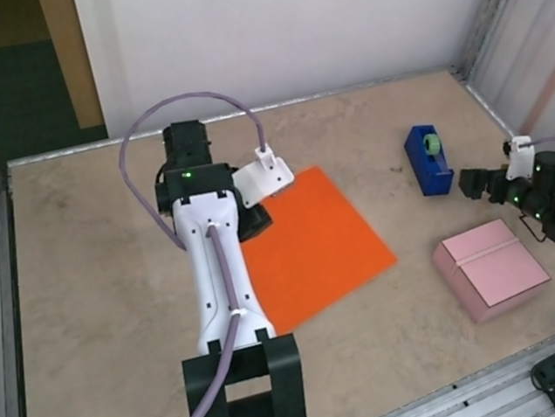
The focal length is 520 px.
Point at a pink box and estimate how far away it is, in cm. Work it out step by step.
Pixel: (498, 280)
Edge pixels: (453, 292), (522, 244)
Span in pixels = sqrt((522 - 453)^2 + (292 - 244)^2) = 84 px
Actual span ≈ 15.7 cm
Distance = focal length * actual span / span in pixels = 520 * 15.7 / 84 = 97.2 cm
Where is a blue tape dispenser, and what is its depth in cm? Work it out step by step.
Pixel: (421, 152)
Edge pixels: (415, 126), (443, 194)
Span in pixels = sqrt((443 - 415)^2 + (194 - 126)^2) = 74 px
Actual span ≈ 16.3 cm
Distance = focal length * actual span / span in pixels = 520 * 16.3 / 74 = 114.5 cm
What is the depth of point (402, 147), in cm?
121.9
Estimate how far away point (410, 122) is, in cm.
127.8
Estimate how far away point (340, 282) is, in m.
0.965
